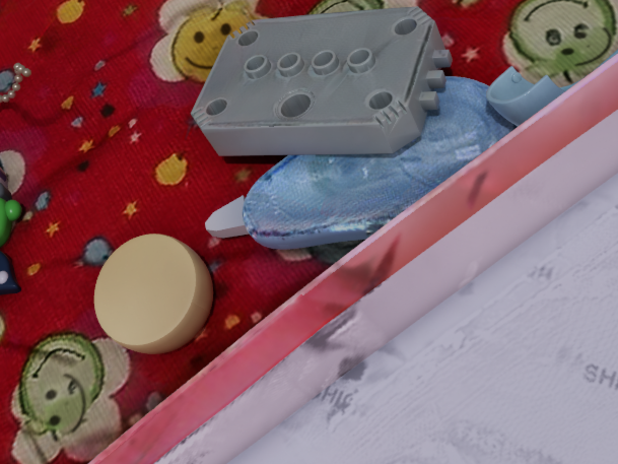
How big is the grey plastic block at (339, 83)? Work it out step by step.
Physical size ≈ 6.7 cm
Edge pixels: (200, 93), (445, 77)
Size in the image = √((445 - 200)² + (93 - 77)²) = 246 px
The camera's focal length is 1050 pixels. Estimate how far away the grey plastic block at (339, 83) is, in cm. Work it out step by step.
Depth = focal length × physical size / size in the image = 1050 × 6.7 / 246 = 28.6 cm
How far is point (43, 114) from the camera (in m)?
0.32
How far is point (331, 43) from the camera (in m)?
0.28
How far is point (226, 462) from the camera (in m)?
0.25
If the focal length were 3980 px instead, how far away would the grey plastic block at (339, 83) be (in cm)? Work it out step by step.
Depth = focal length × physical size / size in the image = 3980 × 6.7 / 246 = 108.4 cm
